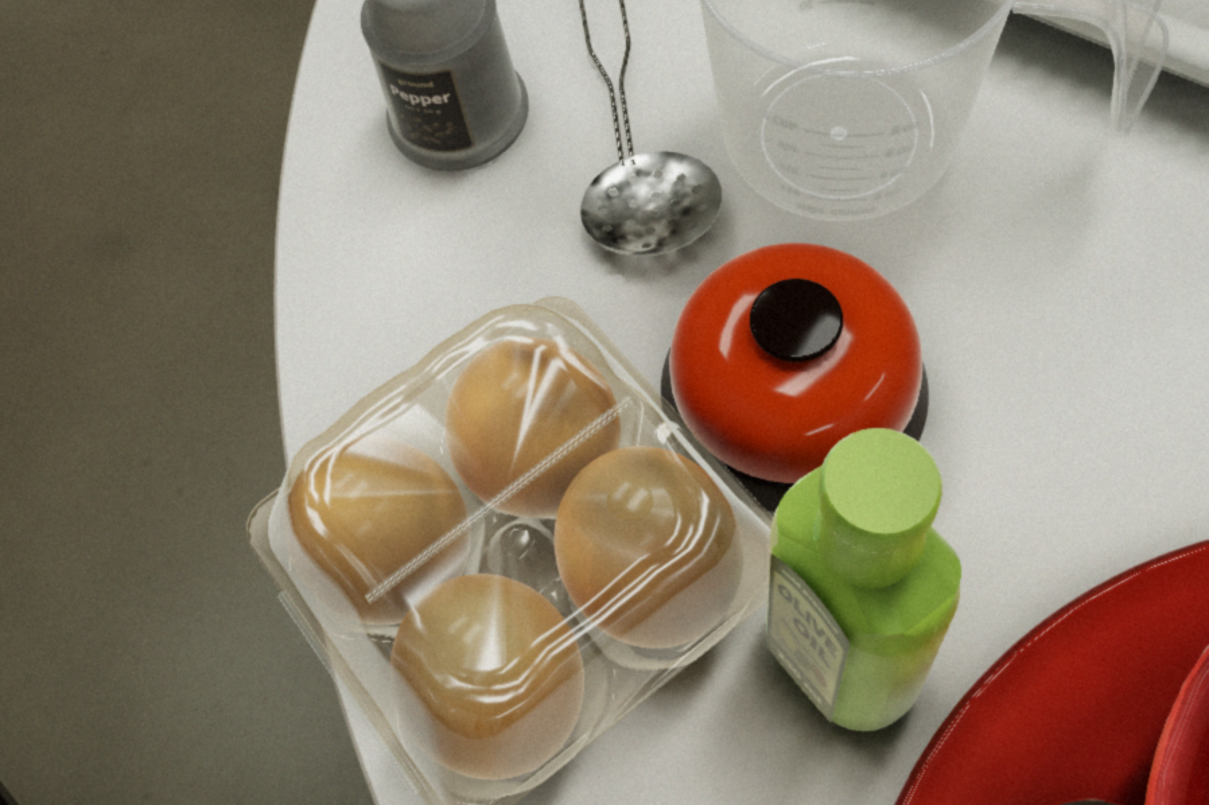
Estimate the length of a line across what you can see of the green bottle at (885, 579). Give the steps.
True span: about 4.1 cm
Edges: (768, 574), (959, 583)
Span in pixels = sqrt((959 - 768)^2 + (583 - 574)^2) = 191 px
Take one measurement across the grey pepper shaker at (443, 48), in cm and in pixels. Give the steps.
True span: about 3.9 cm
Edges: (375, 71), (502, 29)
Span in pixels = sqrt((502 - 375)^2 + (71 - 29)^2) = 134 px
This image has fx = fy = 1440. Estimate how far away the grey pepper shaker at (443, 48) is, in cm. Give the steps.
Distance from the camera = focal length * true span / span in pixels = 1440 * 3.9 / 134 = 41.9 cm
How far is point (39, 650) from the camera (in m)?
1.180
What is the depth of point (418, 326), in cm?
42.3
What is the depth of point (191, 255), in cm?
134.5
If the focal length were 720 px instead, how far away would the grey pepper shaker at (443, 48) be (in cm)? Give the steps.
Distance from the camera = focal length * true span / span in pixels = 720 * 3.9 / 134 = 21.0 cm
